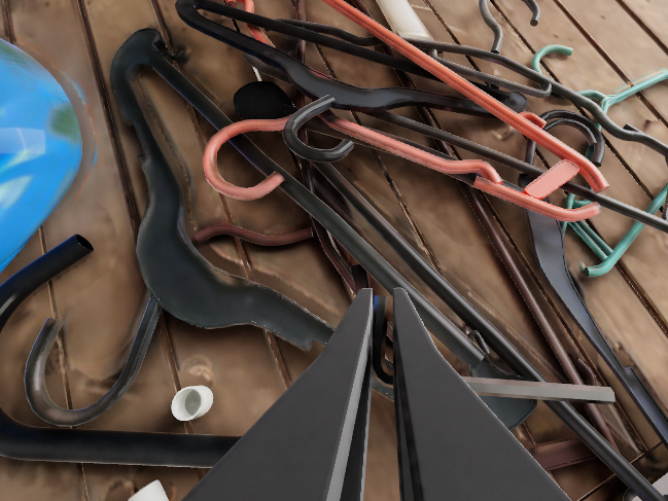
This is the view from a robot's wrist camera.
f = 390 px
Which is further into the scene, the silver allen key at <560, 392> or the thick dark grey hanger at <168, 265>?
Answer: The thick dark grey hanger.
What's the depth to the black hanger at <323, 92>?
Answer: Approx. 230 millimeters.
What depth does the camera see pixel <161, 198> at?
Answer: Approx. 249 millimeters.
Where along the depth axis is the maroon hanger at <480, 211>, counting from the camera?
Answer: Approx. 223 millimeters.
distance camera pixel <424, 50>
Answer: Approx. 254 millimeters.
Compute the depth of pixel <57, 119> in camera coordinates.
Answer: Approx. 262 millimeters.
